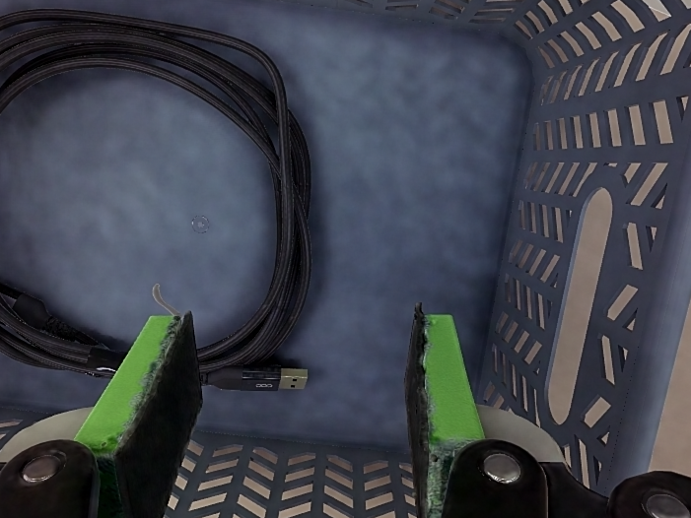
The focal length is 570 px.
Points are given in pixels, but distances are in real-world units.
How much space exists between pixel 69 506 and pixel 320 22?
0.23 m

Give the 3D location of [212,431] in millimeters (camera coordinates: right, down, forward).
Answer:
(-65, 85, 278)

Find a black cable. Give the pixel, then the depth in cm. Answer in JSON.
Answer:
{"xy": [21, 313], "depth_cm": 26.2}

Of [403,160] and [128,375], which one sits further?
[403,160]

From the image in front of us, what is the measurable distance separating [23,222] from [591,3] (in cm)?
25.2

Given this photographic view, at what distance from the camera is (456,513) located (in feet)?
0.21

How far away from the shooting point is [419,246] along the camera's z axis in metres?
0.27

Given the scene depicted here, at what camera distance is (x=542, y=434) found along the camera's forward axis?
0.278ft

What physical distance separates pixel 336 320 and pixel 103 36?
0.519ft

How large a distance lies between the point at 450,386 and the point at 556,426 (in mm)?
118

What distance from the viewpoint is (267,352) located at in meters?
0.26

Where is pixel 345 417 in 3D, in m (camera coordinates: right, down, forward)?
(0.000, 0.079, 0.281)

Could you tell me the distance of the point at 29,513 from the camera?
0.07m

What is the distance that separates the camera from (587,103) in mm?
195

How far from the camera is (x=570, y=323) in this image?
27.5cm

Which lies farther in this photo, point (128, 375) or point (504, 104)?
point (504, 104)

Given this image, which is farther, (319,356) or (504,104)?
(319,356)

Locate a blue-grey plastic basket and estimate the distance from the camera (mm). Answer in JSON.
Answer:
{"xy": [461, 106], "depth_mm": 255}

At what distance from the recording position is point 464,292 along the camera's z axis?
10.62 inches
